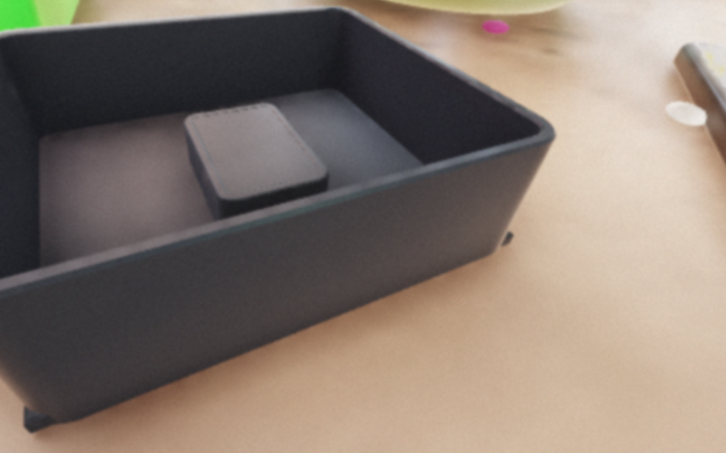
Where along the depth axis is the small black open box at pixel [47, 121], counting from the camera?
About 87 mm.
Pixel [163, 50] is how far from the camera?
About 91 mm.
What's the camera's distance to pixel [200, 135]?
About 76 mm.
